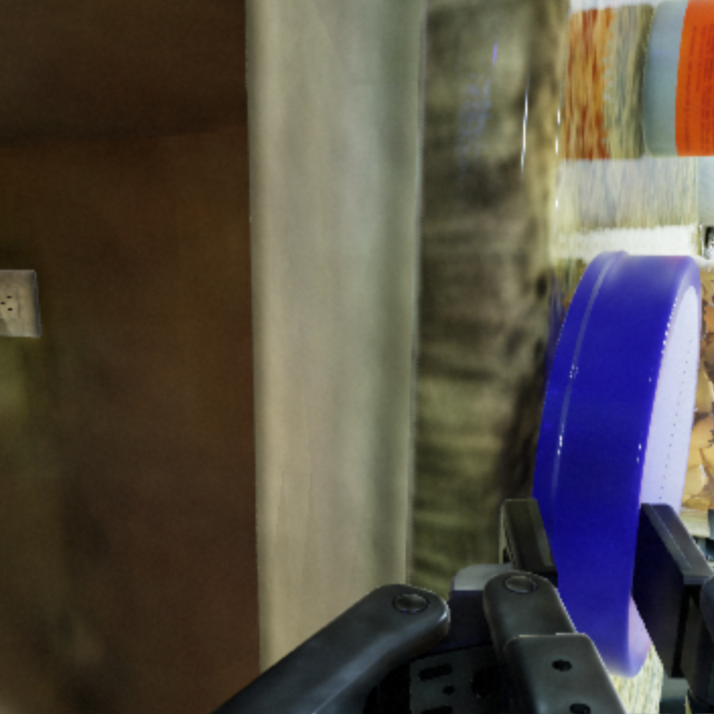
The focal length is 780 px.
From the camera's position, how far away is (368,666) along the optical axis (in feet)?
0.333

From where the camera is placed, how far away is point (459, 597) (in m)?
0.127

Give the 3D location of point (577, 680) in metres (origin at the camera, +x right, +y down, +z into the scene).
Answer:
(0.027, 0.040, 0.087)

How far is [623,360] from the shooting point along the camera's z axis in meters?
0.163

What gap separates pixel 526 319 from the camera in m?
0.194

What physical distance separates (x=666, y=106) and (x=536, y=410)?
14.0cm

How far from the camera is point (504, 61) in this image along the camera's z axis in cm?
19.2

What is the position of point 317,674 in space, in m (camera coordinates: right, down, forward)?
(-0.005, 0.043, 0.099)

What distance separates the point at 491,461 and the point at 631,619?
0.053 metres

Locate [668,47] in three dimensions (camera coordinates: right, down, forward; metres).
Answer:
(0.105, -0.099, 0.275)

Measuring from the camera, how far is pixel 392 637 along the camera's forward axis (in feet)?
0.352

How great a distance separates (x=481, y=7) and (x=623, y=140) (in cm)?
9.3

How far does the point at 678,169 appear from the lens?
39.0cm

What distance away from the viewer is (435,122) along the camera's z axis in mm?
202

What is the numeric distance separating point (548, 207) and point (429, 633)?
120 millimetres

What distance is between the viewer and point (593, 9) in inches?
8.50
